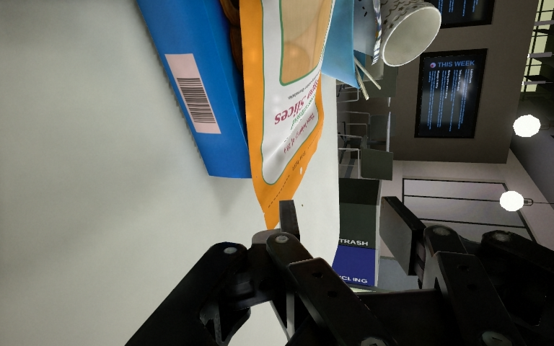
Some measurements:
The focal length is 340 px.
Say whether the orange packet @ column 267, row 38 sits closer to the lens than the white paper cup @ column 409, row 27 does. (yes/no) Yes.
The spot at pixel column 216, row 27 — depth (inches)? 6.8 inches.
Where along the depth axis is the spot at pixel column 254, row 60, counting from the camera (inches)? 7.4 inches.
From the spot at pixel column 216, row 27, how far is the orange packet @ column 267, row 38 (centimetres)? 3.0 centimetres.
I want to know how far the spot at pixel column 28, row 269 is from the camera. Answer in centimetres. 13.0 centimetres.
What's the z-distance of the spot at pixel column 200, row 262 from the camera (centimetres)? 10.8 centimetres.
